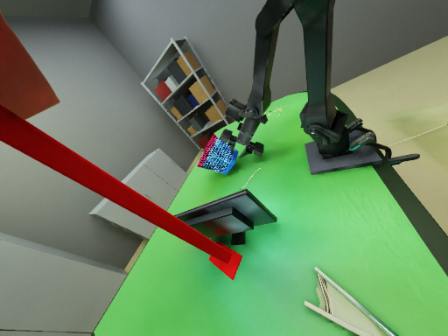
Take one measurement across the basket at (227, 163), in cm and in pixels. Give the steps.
Actual size ≈ 14.8 cm
Edges: (204, 149), (232, 166)
Size in the image = √((232 − 204)² + (166 − 149)²) = 33 px
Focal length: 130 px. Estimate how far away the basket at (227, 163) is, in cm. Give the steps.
Depth = focal length × actual size ÷ size in the image = 130 × 14.8 ÷ 33 = 58.3 cm
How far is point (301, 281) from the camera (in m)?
0.248
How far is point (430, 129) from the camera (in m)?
0.923
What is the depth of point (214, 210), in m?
0.315
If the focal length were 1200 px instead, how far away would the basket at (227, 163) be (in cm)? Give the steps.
Depth = focal length × actual size ÷ size in the image = 1200 × 14.8 ÷ 33 = 538.2 cm
